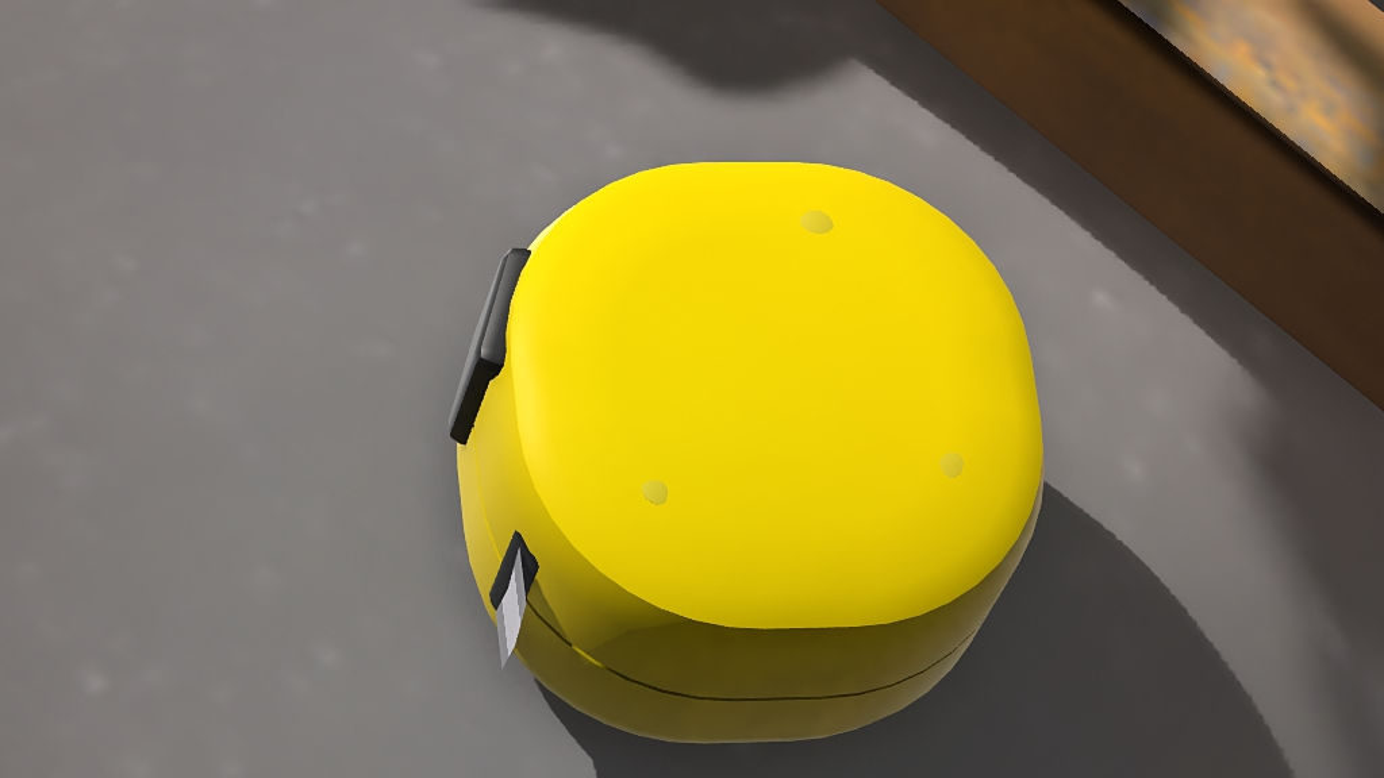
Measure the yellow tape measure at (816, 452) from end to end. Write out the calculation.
True span ~ 6.5 cm
Edges: (456, 452), (1043, 452)
Apparent span = 1043 - 456 = 587 px
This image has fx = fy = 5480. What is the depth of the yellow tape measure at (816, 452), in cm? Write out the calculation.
Distance = focal length * true span / apparent span = 5480 * 6.5 / 587 = 60.7 cm
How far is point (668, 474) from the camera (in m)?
0.592
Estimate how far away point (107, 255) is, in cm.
65.3
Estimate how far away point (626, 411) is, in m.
0.594
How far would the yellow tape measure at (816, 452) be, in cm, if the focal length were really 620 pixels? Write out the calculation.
Distance = focal length * true span / apparent span = 620 * 6.5 / 587 = 6.9 cm
